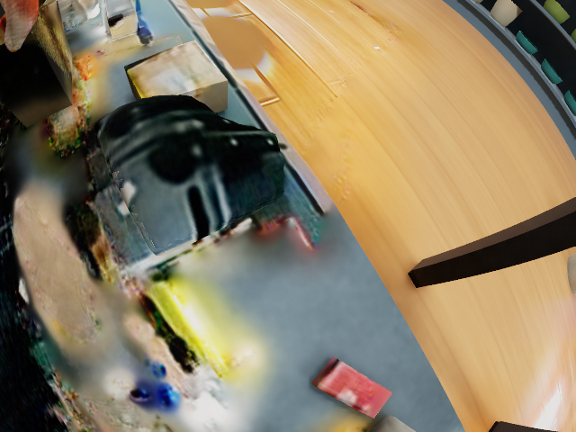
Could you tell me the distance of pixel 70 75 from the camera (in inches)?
11.22

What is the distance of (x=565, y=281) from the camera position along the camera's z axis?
638mm

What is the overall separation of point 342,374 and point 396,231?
0.37 m

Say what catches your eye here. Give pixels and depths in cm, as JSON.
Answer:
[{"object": "pink box", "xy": [348, 388], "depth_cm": 21.8}, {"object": "cream box", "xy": [192, 66], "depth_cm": 27.0}, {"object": "black bag", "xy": [220, 172], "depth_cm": 19.4}]

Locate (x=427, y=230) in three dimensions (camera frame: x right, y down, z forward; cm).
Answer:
(31.5, 3.4, 54.2)

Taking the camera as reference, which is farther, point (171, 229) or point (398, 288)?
point (398, 288)

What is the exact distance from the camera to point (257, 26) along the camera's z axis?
26.88 inches

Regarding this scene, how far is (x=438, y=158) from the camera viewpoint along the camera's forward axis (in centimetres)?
63.2

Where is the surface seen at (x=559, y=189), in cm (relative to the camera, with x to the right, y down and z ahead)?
(139.6, -13.7, 83.9)

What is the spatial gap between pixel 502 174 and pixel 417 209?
0.49 metres

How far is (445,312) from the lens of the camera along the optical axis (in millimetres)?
483

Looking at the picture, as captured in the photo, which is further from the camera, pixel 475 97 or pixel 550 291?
pixel 475 97

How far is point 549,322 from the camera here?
54.9 centimetres

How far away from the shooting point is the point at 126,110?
20.3 cm

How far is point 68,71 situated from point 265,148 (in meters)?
0.38

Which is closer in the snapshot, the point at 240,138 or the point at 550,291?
the point at 240,138

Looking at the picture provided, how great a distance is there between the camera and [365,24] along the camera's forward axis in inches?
32.73

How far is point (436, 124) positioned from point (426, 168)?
20.4cm
